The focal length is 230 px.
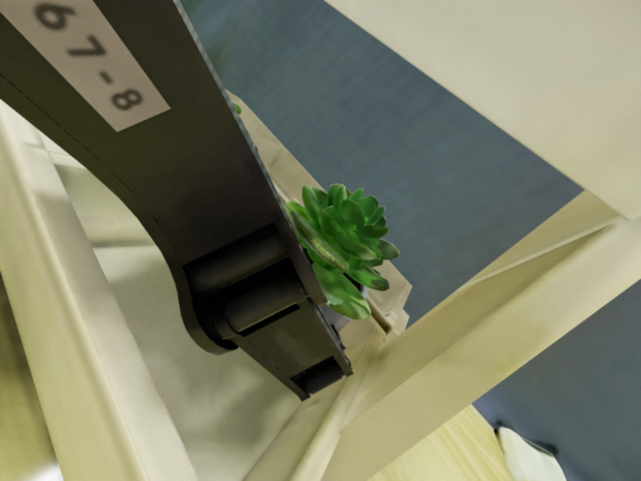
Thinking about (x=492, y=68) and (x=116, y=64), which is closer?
(x=116, y=64)

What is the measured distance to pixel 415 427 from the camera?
0.072 m

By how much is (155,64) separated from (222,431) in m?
0.120

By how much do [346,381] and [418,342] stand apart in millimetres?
35

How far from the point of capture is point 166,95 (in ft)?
0.113

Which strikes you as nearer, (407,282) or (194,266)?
(194,266)

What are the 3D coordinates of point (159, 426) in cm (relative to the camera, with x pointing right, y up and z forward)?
(-3.5, -4.1, 4.9)

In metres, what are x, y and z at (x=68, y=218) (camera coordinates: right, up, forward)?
(-0.075, 0.007, 0.067)

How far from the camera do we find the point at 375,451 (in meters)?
0.074

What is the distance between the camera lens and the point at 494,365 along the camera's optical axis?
0.231 feet

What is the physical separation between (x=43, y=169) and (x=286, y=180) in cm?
27.6

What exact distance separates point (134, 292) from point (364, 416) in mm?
112

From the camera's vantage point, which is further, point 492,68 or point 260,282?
point 492,68

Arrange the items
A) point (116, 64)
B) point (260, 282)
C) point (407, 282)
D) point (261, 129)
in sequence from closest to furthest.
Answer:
point (116, 64), point (260, 282), point (407, 282), point (261, 129)

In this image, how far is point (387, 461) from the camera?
72 millimetres

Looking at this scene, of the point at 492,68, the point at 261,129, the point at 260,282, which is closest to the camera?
the point at 260,282

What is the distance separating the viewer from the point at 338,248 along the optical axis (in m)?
0.093

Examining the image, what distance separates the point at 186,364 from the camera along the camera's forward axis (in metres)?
0.100

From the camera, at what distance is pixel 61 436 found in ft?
0.209

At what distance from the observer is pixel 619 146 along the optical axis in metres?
0.065

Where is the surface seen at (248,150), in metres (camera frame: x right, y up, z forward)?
(-0.014, 0.017, 0.043)

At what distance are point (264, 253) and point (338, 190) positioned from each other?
0.058 m

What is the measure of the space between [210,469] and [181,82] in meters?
0.118
